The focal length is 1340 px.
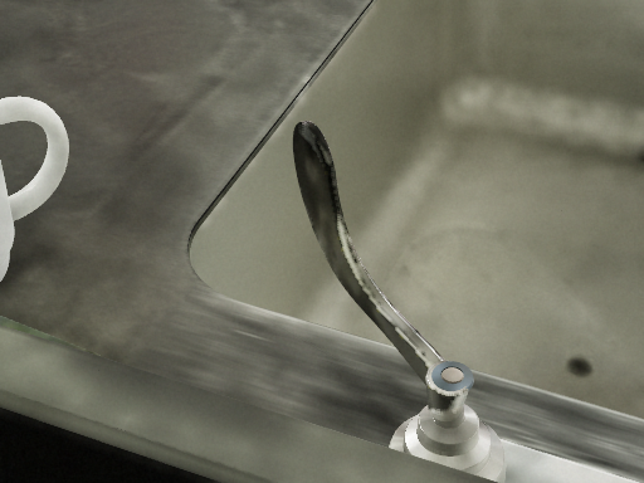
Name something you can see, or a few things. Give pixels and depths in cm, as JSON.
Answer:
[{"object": "white mug", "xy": [9, 205], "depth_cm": 57.1}, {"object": "tap handle", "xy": [443, 374], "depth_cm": 44.5}]

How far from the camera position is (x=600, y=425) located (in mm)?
510

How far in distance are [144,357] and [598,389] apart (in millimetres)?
289

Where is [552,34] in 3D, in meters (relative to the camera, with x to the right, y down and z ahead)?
(0.150, -0.135, 0.870)

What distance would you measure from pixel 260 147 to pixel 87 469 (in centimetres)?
28.7

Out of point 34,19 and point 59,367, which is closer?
point 59,367

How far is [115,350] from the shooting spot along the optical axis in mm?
546

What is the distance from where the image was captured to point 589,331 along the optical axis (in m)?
0.759

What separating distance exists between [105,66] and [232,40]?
2.75 inches

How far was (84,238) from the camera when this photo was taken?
0.601 metres

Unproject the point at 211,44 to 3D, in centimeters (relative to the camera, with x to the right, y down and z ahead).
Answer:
(-5.9, -10.6, 72.2)

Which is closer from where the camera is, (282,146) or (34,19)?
(282,146)

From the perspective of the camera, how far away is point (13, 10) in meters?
0.753

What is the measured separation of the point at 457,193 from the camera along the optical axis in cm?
84.9

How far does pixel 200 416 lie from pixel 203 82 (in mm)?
335

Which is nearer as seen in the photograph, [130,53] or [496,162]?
[130,53]

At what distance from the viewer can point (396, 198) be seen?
840 mm

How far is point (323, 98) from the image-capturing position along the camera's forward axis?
0.717 metres
